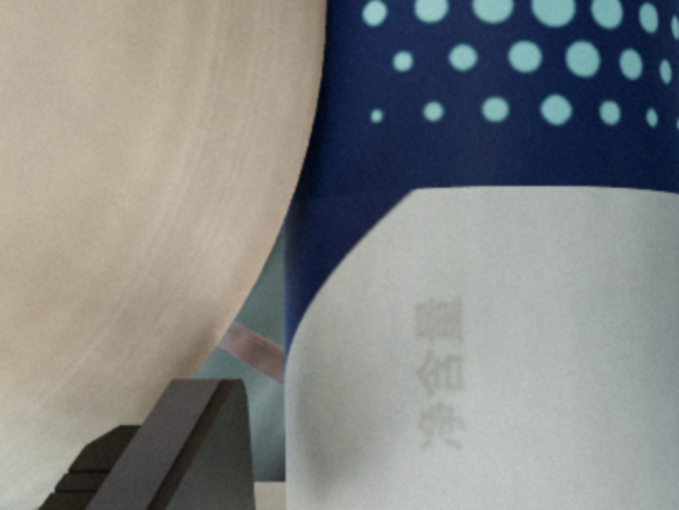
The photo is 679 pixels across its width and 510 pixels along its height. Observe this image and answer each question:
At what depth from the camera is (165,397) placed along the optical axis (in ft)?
0.478

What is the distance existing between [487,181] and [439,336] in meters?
0.017

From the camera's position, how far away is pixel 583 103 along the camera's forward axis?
15.3 centimetres

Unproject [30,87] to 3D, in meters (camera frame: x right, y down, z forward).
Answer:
(-0.027, -0.015, 0.132)

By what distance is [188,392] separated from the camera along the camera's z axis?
0.147m

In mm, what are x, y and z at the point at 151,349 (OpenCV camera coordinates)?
(-19, 10, 155)

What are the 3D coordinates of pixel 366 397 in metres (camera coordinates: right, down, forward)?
(0.003, 0.015, 0.155)

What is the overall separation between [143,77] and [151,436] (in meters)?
0.033

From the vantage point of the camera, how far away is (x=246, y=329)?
239 mm

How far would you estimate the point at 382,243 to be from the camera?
6.09 inches

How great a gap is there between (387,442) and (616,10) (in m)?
0.052

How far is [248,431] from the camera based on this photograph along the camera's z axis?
155 mm

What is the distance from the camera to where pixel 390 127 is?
6.09 inches

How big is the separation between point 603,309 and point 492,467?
20 mm

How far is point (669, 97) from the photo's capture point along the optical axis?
0.529 feet

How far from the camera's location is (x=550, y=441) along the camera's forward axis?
0.150 meters

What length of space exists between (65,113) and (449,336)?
44 mm
